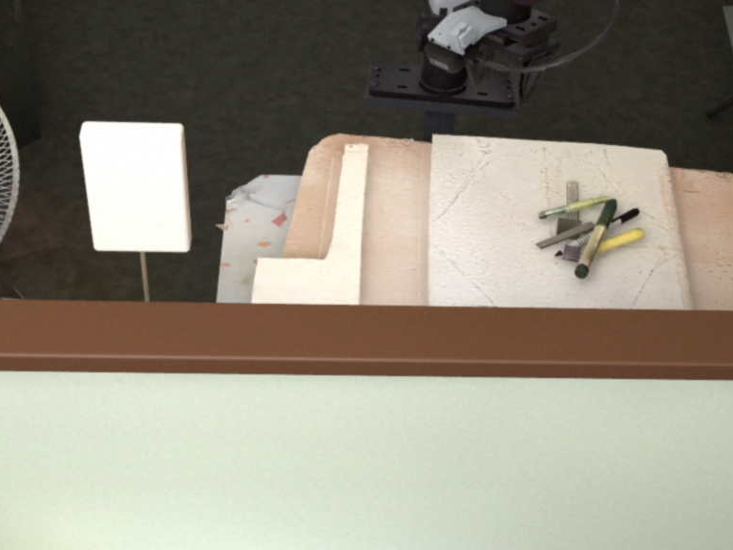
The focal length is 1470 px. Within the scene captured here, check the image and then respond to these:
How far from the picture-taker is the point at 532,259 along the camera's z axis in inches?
67.00

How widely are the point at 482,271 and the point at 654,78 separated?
1649 mm

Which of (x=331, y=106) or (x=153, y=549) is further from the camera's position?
(x=331, y=106)

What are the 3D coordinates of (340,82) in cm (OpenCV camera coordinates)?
(-5.6, -41.2, 315.0)

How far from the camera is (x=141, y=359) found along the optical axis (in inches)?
45.42

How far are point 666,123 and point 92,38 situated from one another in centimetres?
126.1

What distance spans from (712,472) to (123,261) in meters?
1.640

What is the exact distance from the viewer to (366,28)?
3307 mm

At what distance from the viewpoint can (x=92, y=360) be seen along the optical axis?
1154mm

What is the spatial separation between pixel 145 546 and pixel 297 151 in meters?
1.712

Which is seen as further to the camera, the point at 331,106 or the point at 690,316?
the point at 331,106

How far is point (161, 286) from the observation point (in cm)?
266.8

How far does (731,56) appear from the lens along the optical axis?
10.729 ft

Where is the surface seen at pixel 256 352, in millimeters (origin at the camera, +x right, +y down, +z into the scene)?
(-87, 61, 1158)

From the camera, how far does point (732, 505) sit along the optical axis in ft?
4.270

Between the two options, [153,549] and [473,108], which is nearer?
[153,549]

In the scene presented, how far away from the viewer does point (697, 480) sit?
1277mm
